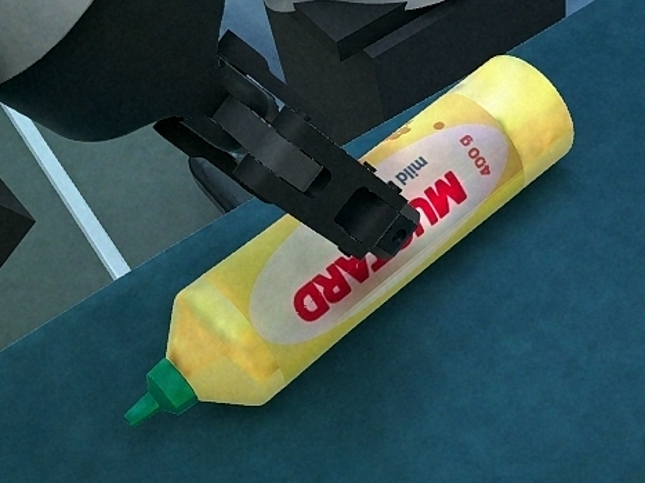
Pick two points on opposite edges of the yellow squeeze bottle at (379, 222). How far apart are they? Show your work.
Real size ≈ 20.6 cm
Endpoints: (183, 378), (553, 85)
Size in pixels = √((553 − 183)² + (378 − 85)²) = 472 px
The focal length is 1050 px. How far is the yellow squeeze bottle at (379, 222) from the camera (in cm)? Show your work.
Distance = focal length × real size / size in pixels = 1050 × 20.6 / 472 = 45.8 cm
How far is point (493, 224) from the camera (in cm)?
49.6
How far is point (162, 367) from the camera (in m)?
0.42
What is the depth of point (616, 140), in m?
0.52
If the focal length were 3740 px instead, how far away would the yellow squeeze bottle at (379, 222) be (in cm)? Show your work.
Distance = focal length × real size / size in pixels = 3740 × 20.6 / 472 = 163.2 cm
